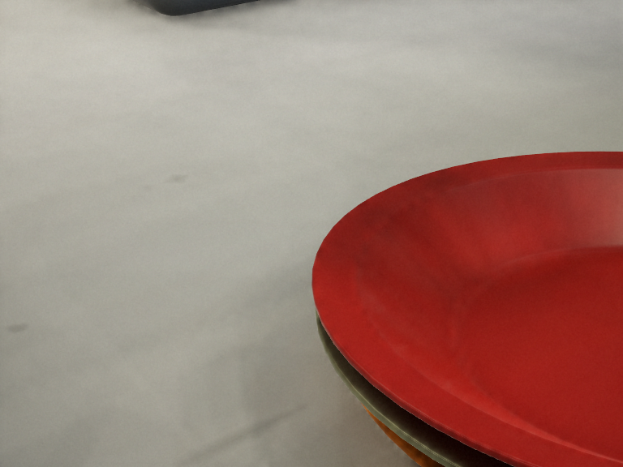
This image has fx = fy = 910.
Query: Camera distance of pixel (324, 61)? Reply in plain English.
Result: It's about 49.0 cm away.
Query: Which one is farther, camera-wise: pixel (542, 303) or pixel (306, 119)? Reply in plain English.
Result: The farther one is pixel (306, 119).
Query: How far away from the viewer does pixel (136, 413) sit? Reply in plain English.
Result: About 24.1 cm.
Query: Need to know if pixel (267, 130) is further from the camera than pixel (390, 235).
Result: yes
Query: What depth would a depth sensor at the camera report for pixel (152, 162)? Reply in plain English.
Result: Somewhere near 37.9 cm.
Query: what's the real distance pixel (542, 303) to pixel (324, 61)
Reply in plain English.
Result: It's about 27.5 cm.
